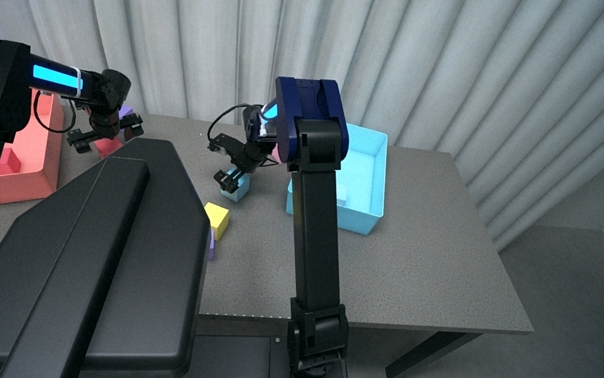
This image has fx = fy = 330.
Estimate, in the real 3D scene, the distance from the spot at column 350, row 150 to the spot at column 380, row 334.

approx 888 mm

which one is more distant the spot at column 160, row 167 or the spot at column 396, row 372

The spot at column 396, row 372 is further away.

In terms of distance from the camera, does the spot at column 466, row 111 exceed the spot at column 2, row 85? Reply YES or NO.

YES

If I'm looking through this camera, how far away is the spot at column 501, row 243?

It's roughly 1734 mm from the lens.

Give the depth of the spot at column 380, row 334 relative to the camera.

Close to 1484 mm.

How far is the spot at column 350, row 150 from where the picture was taken?

The spot at column 350, row 150 sits about 1104 mm away.

